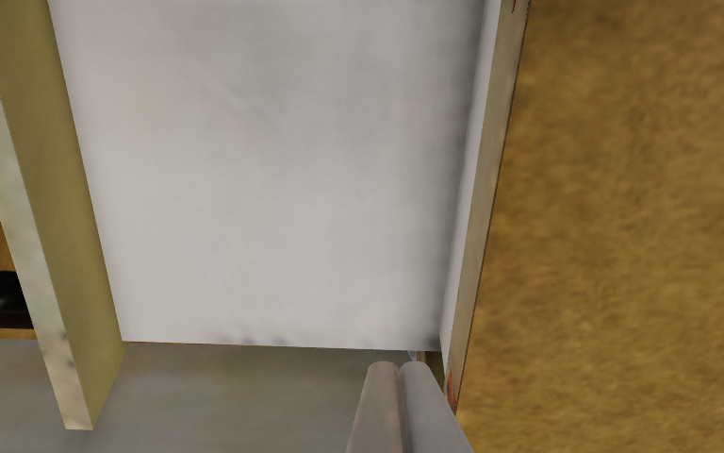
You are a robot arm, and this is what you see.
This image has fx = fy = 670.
how much sideways and how much vertical for the gripper to target the point at (627, 115)
Options: left 0.086m / down 0.041m | right 0.086m / down 0.041m | right 0.086m / up 0.041m | left 0.086m / up 0.041m
right 0.086m / up 0.041m
How much approach distance remains between the fingertips and the point at (627, 115)?
Options: 0.296m | 0.195m | 0.084m | 0.128m
0.128m
The point at (72, 274) is on the left or the right of the end effector?
Options: left | right
left
How far ahead along the tool axis is the point at (328, 252) from the TCP?
Options: 0.280m | 0.432m
0.280m
How far sideways must you move the gripper to be aligned with the point at (328, 252)?
Options: left 0.026m | right 0.026m
left 0.026m
